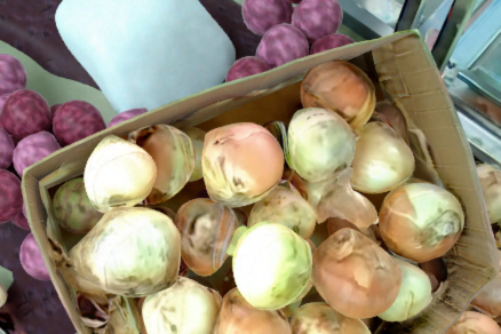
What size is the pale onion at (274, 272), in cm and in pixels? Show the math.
True size ≈ 9.5 cm
Endpoints: (260, 222), (284, 306)
Size in pixels = √((284 − 260)² + (306 − 222)²) = 87 px
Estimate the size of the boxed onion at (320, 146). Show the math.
True size ≈ 8.6 cm
Endpoints: (315, 182), (327, 109)
Size in pixels = √((327 − 315)² + (182 − 109)²) = 74 px
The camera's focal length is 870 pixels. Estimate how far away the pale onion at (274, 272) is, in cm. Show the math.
Depth = focal length × true size ÷ size in pixels = 870 × 9.5 ÷ 87 = 95.0 cm
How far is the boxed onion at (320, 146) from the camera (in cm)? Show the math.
Depth = focal length × true size ÷ size in pixels = 870 × 8.6 ÷ 74 = 101.1 cm
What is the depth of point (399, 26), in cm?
129.0
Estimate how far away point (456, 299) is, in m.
1.045
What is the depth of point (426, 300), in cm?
106.0
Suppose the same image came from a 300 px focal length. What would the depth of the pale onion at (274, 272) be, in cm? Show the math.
Depth = focal length × true size ÷ size in pixels = 300 × 9.5 ÷ 87 = 32.8 cm
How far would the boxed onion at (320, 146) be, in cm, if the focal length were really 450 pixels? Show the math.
Depth = focal length × true size ÷ size in pixels = 450 × 8.6 ÷ 74 = 52.3 cm
